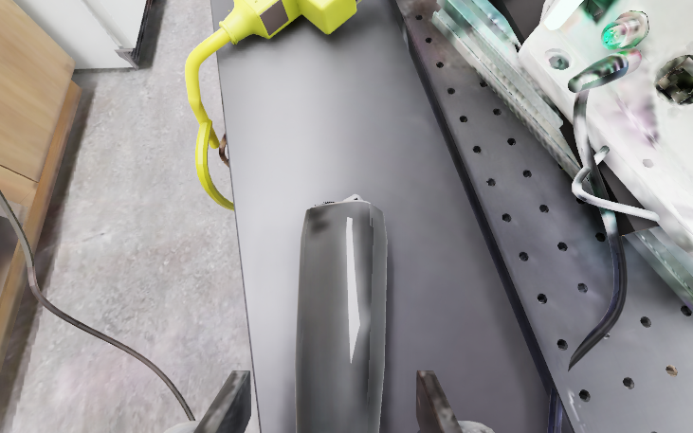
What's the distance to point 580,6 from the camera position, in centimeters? 18.0 cm
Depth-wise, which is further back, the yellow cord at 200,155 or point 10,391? point 10,391
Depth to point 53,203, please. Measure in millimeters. 1012 mm
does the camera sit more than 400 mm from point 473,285 no
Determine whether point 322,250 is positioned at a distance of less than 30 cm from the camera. yes
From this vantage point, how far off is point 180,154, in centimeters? 107.1 cm
